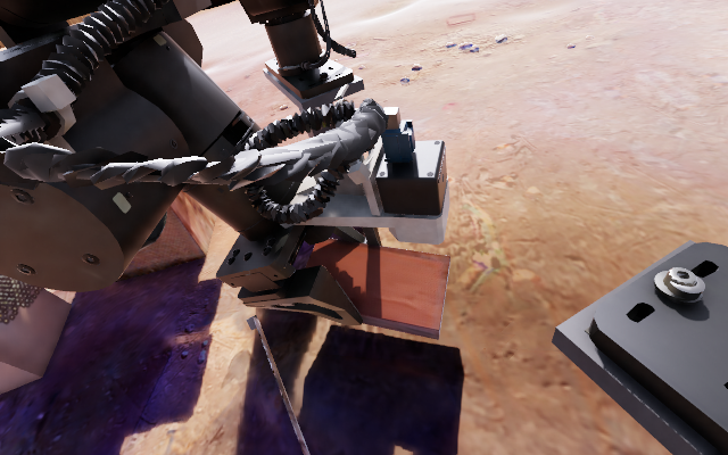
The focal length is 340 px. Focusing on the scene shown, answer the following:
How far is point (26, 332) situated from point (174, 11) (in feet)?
1.327

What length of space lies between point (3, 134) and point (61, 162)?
37 mm

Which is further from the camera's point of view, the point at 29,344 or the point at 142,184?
the point at 29,344

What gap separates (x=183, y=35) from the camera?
182 millimetres

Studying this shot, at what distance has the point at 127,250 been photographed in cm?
11.5

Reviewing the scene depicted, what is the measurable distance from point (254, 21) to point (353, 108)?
0.359 meters

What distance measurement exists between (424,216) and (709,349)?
0.361ft

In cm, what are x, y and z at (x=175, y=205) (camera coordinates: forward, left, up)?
(39.4, 21.7, 2.6)

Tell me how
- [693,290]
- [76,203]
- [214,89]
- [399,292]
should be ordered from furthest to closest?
1. [399,292]
2. [214,89]
3. [693,290]
4. [76,203]

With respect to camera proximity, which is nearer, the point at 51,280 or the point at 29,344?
the point at 51,280

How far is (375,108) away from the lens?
0.337 feet

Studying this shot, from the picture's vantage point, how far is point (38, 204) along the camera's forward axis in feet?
0.322

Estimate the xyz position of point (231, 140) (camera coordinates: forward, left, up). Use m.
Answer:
(0.185, 0.072, 0.047)

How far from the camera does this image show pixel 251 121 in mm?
190

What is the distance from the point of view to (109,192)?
10.7 cm

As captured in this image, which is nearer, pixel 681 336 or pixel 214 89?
pixel 681 336

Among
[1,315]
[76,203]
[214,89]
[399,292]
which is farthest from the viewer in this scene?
[1,315]

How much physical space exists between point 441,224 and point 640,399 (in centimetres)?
9.7

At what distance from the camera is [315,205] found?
0.517ft

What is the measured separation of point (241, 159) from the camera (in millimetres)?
65

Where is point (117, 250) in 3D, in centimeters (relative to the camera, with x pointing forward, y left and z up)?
(11.1, 8.0, -0.8)

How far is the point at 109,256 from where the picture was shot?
0.113 meters

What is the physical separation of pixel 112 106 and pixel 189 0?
2.34 inches
